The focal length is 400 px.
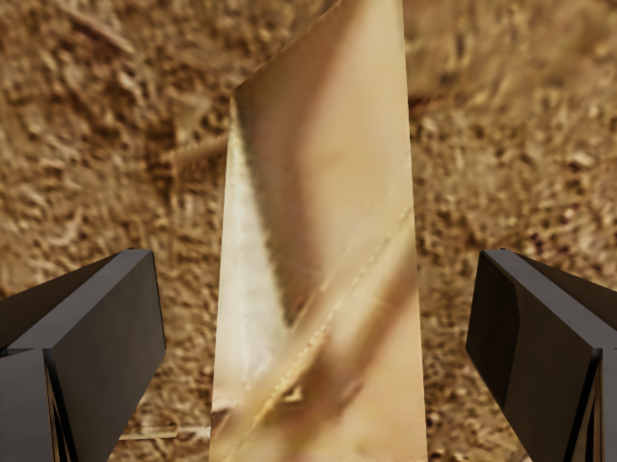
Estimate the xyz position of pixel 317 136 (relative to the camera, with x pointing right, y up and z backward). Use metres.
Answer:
(0.002, 0.022, -0.091)

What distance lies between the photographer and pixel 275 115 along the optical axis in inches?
3.53

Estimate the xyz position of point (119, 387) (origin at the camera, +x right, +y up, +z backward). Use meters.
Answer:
(-0.034, -0.028, -0.072)

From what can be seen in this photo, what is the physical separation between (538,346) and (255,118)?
0.071 meters

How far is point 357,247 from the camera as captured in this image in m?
0.100

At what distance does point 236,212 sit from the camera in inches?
3.81

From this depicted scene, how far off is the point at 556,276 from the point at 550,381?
0.071 ft

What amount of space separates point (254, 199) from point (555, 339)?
0.066 metres

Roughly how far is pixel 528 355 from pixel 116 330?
72 mm

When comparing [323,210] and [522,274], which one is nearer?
[522,274]

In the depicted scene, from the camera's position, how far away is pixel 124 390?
7.5 cm

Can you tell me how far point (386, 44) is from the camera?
85 millimetres

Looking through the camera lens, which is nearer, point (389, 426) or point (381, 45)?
point (381, 45)

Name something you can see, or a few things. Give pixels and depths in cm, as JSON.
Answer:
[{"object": "wood scrap", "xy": [324, 393], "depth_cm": 11.4}]

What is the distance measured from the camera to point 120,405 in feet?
0.239

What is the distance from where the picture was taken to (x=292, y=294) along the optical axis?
10.4cm

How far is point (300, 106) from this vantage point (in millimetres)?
89

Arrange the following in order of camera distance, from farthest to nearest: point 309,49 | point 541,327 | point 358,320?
point 358,320
point 309,49
point 541,327
